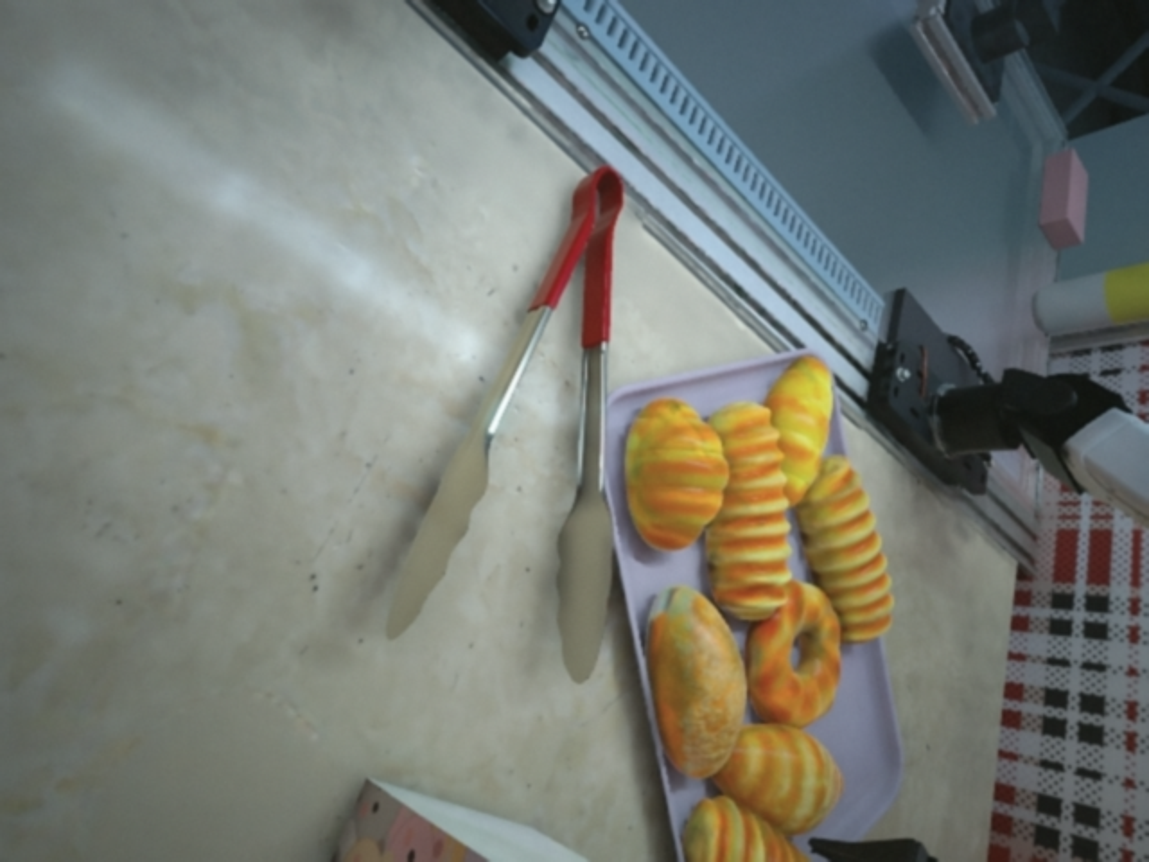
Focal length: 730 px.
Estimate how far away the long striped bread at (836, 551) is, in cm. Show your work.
Actual span ≈ 5.9 cm
Opposite edges: (806, 560), (881, 539)
Apparent span = √((881 - 806)² + (560 - 539)²) = 78 px
Distance = focal length × actual span / apparent span = 730 × 5.9 / 78 = 55.2 cm
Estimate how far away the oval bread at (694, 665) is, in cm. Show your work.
Actual span ≈ 11.2 cm
Opposite edges: (678, 585), (715, 771)
Apparent span = √((715 - 678)² + (771 - 585)²) = 190 px
Distance = focal length × actual span / apparent span = 730 × 11.2 / 190 = 43.0 cm
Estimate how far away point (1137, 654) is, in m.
0.763
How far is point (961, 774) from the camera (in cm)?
70.5
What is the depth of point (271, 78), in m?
0.338
